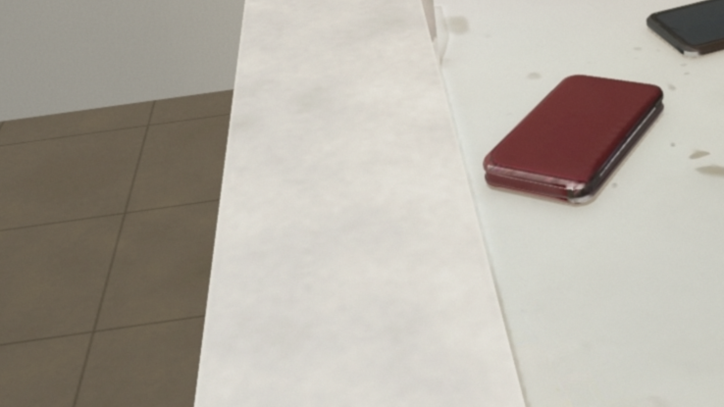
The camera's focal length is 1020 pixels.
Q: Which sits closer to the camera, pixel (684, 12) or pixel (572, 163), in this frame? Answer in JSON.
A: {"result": "pixel (572, 163)"}
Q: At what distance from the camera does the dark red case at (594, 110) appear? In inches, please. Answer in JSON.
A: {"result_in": 29.5}
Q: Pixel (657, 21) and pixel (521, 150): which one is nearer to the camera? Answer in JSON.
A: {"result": "pixel (521, 150)"}
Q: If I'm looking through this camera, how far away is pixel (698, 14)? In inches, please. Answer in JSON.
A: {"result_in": 34.8}
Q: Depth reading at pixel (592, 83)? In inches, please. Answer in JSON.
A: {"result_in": 30.9}
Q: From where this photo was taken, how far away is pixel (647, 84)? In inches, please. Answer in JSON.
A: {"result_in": 30.4}
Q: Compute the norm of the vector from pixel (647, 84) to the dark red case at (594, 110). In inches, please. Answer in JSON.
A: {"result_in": 2.2}
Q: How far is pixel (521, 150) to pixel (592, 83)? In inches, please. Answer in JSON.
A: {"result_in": 4.4}
